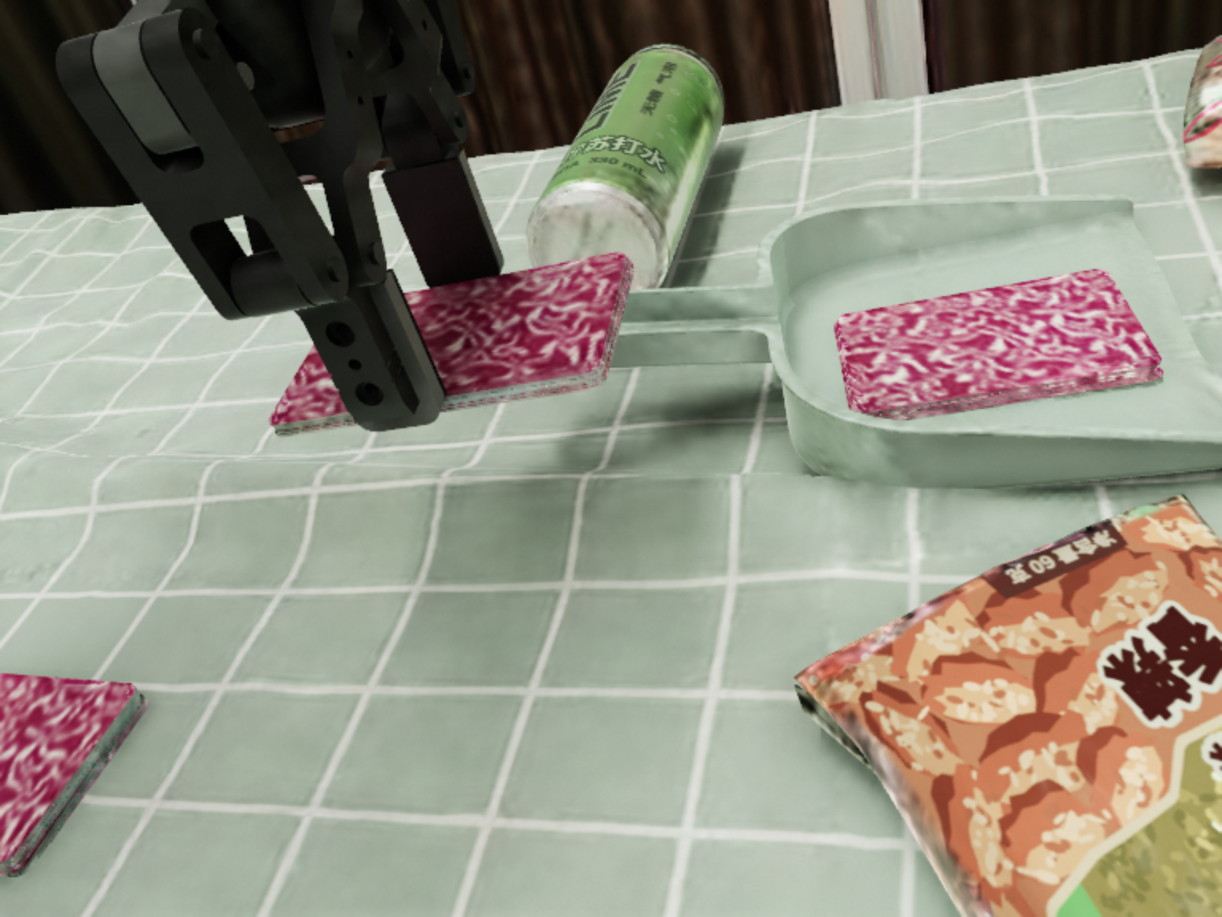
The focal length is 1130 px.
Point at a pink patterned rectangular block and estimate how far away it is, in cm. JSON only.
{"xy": [893, 379], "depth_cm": 34.8}
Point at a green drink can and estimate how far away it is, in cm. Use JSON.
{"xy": [645, 126], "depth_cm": 44.2}
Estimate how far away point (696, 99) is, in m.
0.480
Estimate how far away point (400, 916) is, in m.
0.250
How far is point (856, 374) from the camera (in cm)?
35.5
